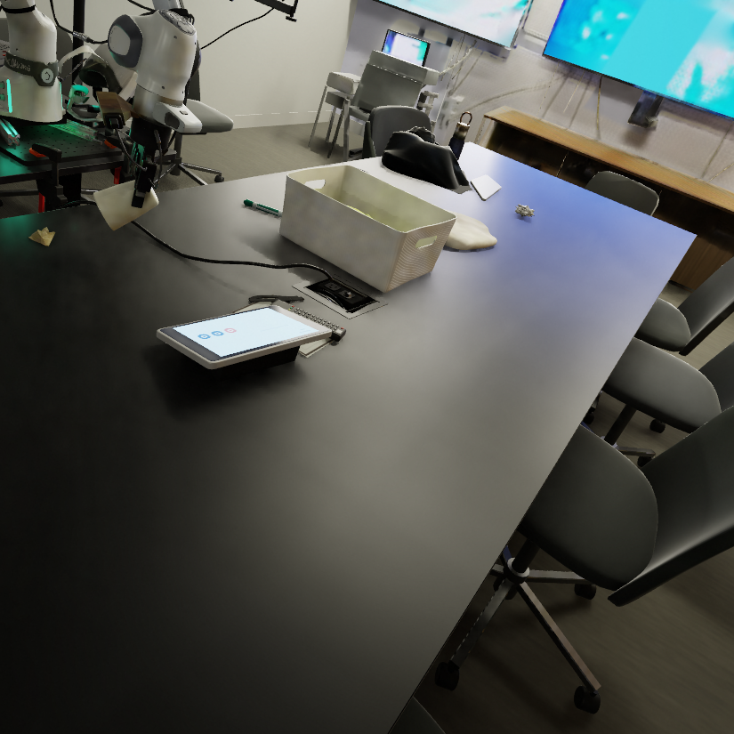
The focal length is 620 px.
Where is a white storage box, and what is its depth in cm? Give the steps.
Location: (333, 229)
Edges: (285, 190), (436, 261)
Apparent size = sqrt((436 - 285)**2 + (261 - 190)**2) = 167 px
Actual size ~ 43.7 cm
Depth = focal length * actual size / apparent size = 620 * 43.7 / 167 = 162.2 cm
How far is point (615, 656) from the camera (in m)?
1.727
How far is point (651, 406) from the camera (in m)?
1.954
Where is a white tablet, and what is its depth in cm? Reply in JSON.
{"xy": [258, 340], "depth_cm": 108.9}
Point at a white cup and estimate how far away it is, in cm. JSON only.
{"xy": [117, 198], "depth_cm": 124.0}
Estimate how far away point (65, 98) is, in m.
2.007
